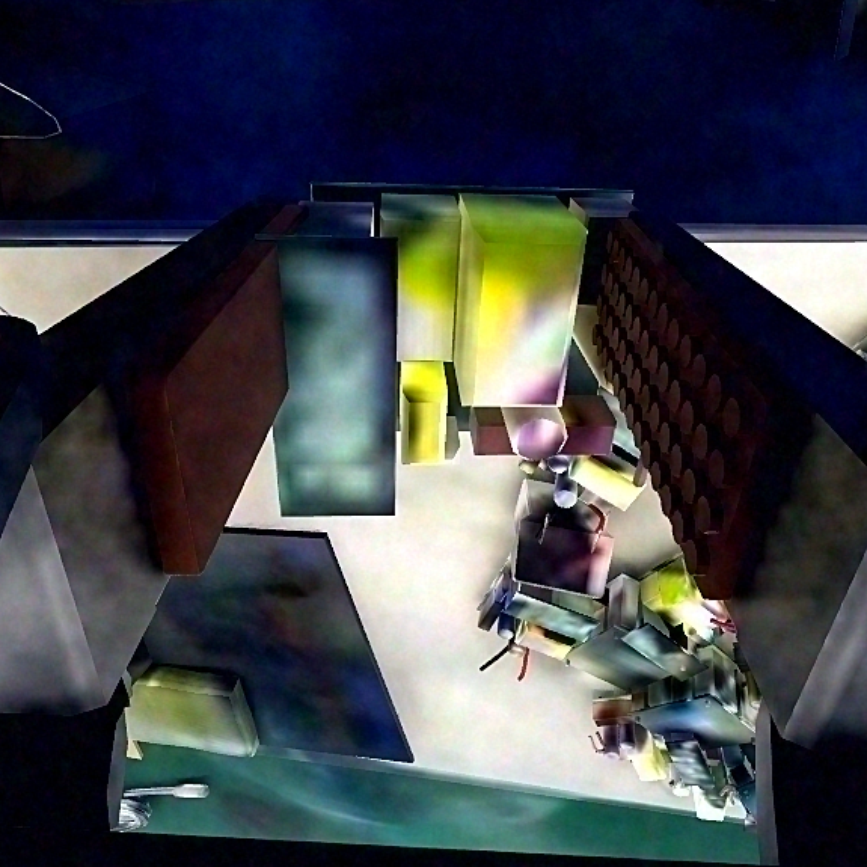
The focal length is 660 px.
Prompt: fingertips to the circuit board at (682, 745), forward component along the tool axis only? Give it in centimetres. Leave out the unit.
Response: 12.6

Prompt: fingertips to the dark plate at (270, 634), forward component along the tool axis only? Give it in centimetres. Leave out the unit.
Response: 18.5

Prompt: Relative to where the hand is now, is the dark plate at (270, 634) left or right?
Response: left

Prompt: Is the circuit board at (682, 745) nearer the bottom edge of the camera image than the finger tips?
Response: yes

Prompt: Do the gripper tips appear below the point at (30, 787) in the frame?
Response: no

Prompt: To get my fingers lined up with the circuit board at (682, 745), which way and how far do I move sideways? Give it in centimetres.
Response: right: 12.5

